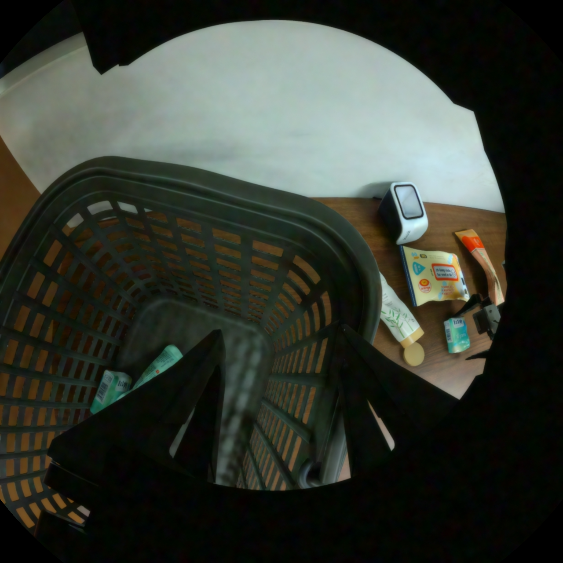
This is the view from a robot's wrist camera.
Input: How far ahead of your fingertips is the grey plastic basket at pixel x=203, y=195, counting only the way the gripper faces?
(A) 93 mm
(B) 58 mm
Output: (A) 93 mm
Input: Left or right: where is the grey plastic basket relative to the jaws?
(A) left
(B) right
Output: (A) left
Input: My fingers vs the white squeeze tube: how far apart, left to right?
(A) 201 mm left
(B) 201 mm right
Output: (B) 201 mm right
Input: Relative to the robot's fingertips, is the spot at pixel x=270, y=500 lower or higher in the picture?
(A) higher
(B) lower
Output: (B) lower
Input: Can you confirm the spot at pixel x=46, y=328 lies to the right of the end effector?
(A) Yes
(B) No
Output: (B) No
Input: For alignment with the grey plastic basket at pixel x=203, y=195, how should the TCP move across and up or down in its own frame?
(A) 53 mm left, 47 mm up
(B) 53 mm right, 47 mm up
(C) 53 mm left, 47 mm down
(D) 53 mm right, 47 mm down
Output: (A) 53 mm left, 47 mm up
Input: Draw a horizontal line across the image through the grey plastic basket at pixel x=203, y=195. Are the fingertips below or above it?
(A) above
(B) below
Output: (B) below
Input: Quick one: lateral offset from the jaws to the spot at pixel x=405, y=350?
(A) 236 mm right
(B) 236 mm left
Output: (A) 236 mm right
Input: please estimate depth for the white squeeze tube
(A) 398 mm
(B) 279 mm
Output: (A) 398 mm
